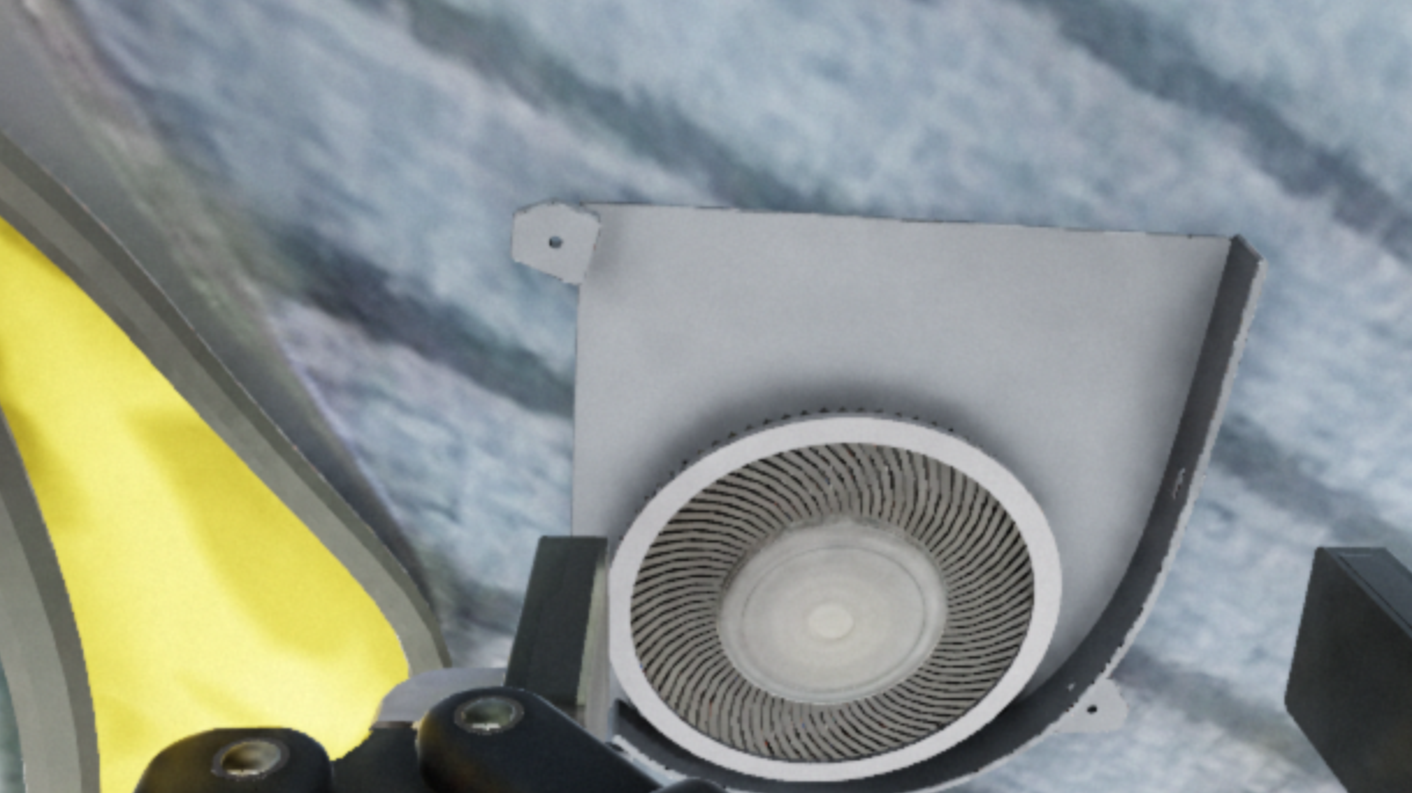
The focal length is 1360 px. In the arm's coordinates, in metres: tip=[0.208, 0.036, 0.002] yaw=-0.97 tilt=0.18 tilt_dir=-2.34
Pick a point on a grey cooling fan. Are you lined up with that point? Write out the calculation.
Grey cooling fan: at (891, 571)
Spot straight below the gripper: (926, 532)
Gap right in the picture ≈ -0.005 m
Gap up in the picture ≈ -0.005 m
Picture right, in the arm's axes = (cos(yaw), sin(yaw)) = (cos(-0.97), sin(-0.97)) = (0.565, -0.825)
Picture up, in the arm's axes = (-sin(yaw), cos(yaw)) = (0.825, 0.565)
Move = gap right × picture right + gap up × picture up = -0.005 × (0.565, -0.825) + (-0.005) × (0.825, 0.565) = (-0.007, 0.001) m
Goal = tip + move = (0.208, 0.036) + (-0.007, 0.001) = (0.201, 0.037) m
Length of the move = √((-0.007)² + 0.001²) = 0.007 m
Lined up (within 0.02 m)? 0.007 < 0.02, so yes
